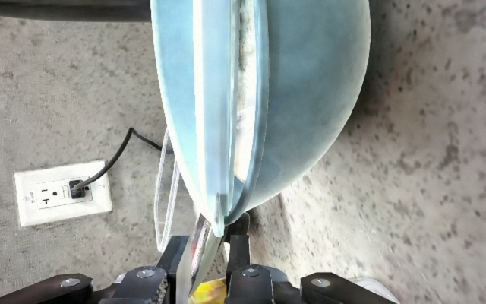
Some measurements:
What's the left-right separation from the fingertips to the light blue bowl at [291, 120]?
1.3 inches to the right
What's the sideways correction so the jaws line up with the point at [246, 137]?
0.6 inches to the right
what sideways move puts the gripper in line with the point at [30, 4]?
6.5 inches to the left
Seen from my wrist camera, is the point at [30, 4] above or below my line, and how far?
5.8 inches up
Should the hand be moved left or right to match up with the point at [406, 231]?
right
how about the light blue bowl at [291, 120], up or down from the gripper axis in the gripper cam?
up
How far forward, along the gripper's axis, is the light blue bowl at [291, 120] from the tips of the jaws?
around 0.5 inches
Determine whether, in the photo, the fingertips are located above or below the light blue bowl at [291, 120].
below
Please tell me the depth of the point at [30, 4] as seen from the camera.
around 12.6 inches
